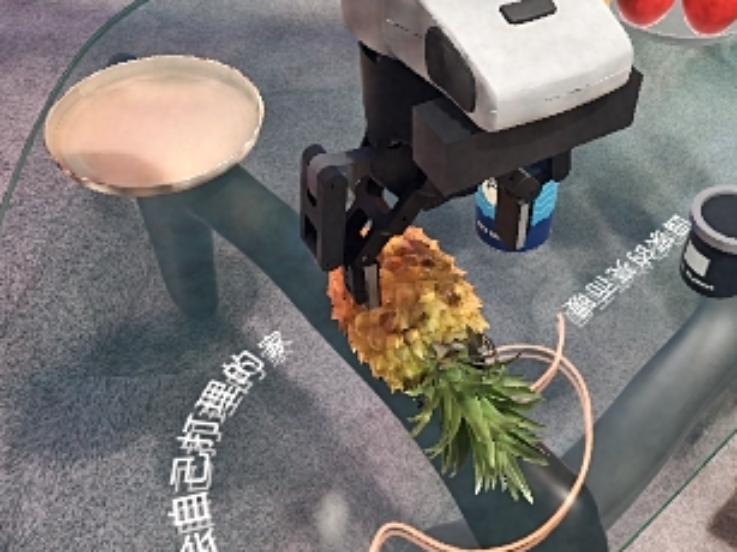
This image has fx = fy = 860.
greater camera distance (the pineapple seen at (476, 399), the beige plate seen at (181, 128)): beige plate
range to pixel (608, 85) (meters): 0.31
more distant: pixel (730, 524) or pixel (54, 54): pixel (54, 54)
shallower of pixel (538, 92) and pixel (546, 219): pixel (538, 92)
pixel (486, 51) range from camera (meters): 0.29
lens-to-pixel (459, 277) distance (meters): 0.60
